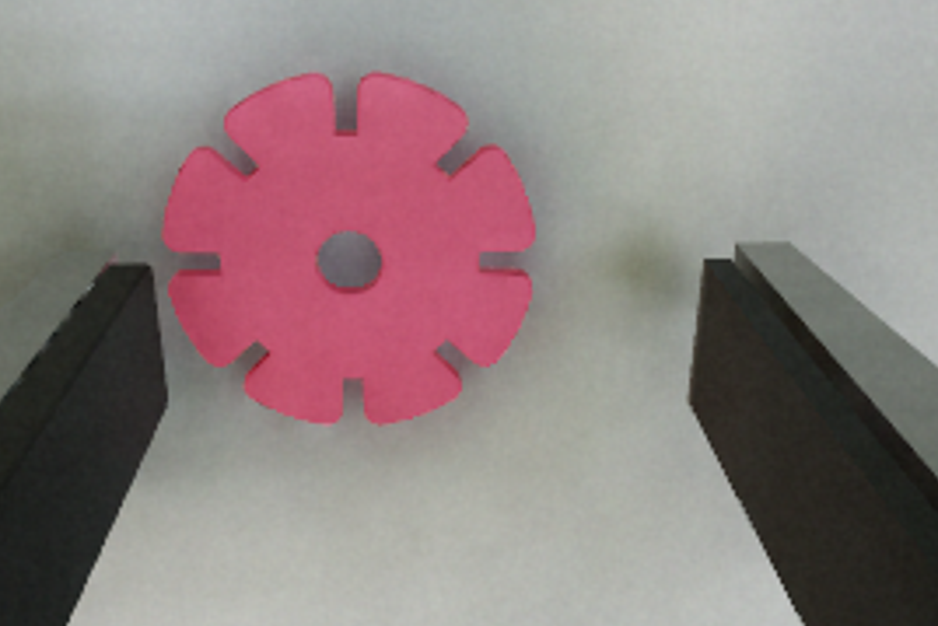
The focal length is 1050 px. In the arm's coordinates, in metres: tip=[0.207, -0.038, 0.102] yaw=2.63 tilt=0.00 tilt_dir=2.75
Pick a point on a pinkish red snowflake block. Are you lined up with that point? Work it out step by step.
Pinkish red snowflake block: pixel (299, 323)
Where the gripper would land: (422, 282)
Offset right in the picture ≈ -0.012 m
Offset up in the picture ≈ -0.003 m
Picture right, in the arm's axes = (cos(yaw), sin(yaw)) = (cos(2.63), sin(2.63)) = (-0.872, 0.490)
Picture up, in the arm's axes = (-sin(yaw), cos(yaw)) = (-0.490, -0.872)
Move = offset right * picture right + offset up * picture up = -0.012 * (-0.872, 0.490) + (-0.003) * (-0.490, -0.872) = (0.012, -0.003) m
New position = tip + move = (0.207, -0.038) + (0.012, -0.003) = (0.219, -0.041) m
Length of the move = sqrt(0.012^2 + (-0.003)^2) = 0.012 m
Lined up (within 0.02 m)? 0.012 < 0.02, so yes
